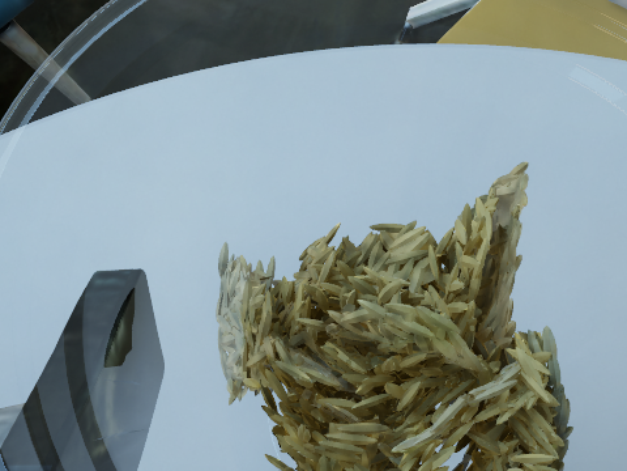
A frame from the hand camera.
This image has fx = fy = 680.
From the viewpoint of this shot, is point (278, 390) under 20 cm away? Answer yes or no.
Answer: yes
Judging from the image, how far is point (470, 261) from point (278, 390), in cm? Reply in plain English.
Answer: Taking depth into account, point (470, 261) and point (278, 390) are 4.0 cm apart.
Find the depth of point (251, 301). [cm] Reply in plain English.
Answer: The range from the camera to point (251, 301) is 12.5 cm.
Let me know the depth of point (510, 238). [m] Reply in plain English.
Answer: Point (510, 238) sits 0.119 m from the camera.
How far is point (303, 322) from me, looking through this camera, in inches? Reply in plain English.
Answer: Point (303, 322) is at a depth of 4.5 in.
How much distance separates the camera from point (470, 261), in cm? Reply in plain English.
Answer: From the lens, point (470, 261) is about 11.7 cm away.
